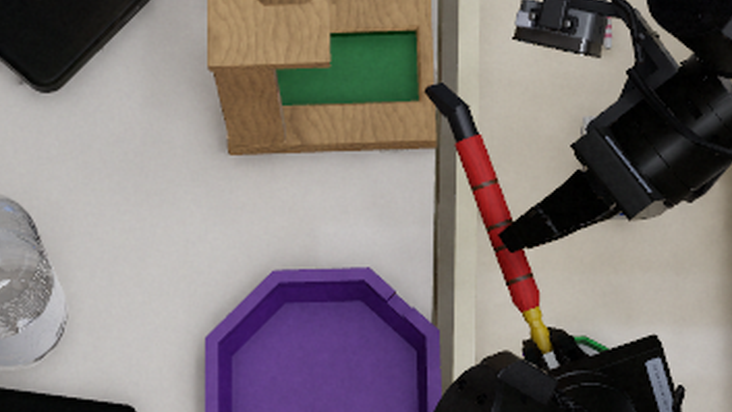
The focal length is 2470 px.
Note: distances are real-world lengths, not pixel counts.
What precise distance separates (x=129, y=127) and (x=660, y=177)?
0.399 m

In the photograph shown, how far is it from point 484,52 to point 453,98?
341 mm

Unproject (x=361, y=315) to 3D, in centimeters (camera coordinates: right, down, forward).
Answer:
(-0.2, 6.6, 148.2)

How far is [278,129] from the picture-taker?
1.489 m

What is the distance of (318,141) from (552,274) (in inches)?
7.97

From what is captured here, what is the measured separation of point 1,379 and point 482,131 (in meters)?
0.373

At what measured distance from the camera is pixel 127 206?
4.981 feet

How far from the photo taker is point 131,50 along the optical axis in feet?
5.095

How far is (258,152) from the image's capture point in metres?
1.521

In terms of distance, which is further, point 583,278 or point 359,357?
point 583,278

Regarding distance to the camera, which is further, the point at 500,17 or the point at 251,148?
the point at 500,17

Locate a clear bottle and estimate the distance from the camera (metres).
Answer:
[23,324], 1.407 metres

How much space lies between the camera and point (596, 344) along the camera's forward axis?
1.570 meters

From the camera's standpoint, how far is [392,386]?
57.76 inches

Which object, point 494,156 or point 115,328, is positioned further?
point 494,156

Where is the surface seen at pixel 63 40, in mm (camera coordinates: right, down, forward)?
(-188, -103, 1538)

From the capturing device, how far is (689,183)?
128.1cm

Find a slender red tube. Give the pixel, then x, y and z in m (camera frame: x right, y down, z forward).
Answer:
(453, 106), at (0.047, -0.054, 1.328)

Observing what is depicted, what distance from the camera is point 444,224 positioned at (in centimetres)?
167.9

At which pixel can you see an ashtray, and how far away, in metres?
(307, 388), 1.468 metres
